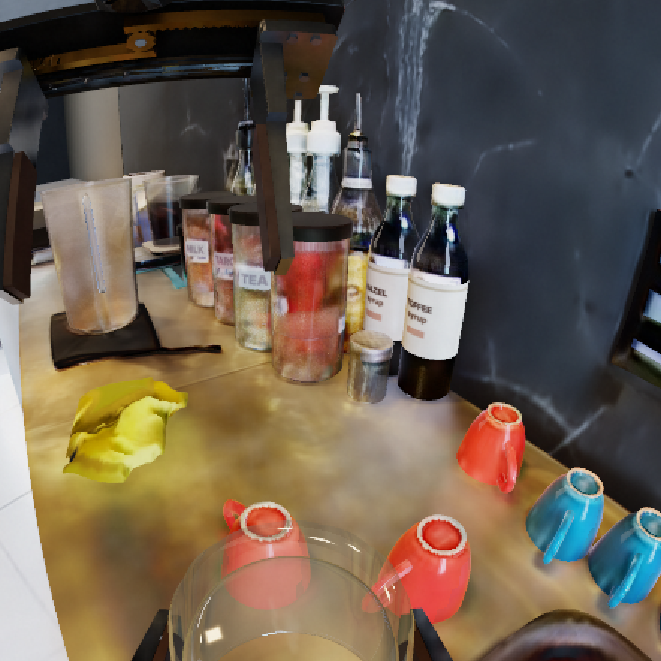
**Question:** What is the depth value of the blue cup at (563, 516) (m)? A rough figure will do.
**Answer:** It's roughly 0.29 m from the lens.

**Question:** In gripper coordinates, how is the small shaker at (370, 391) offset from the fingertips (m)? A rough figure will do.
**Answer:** Looks like 0.09 m right, 0.03 m up and 0.37 m forward.

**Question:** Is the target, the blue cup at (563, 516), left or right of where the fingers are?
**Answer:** I'd say right.

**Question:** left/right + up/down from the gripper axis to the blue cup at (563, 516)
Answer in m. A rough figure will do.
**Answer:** Aligning the claw with the blue cup at (563, 516) in the gripper's own frame takes 0.21 m right and 0.04 m down.

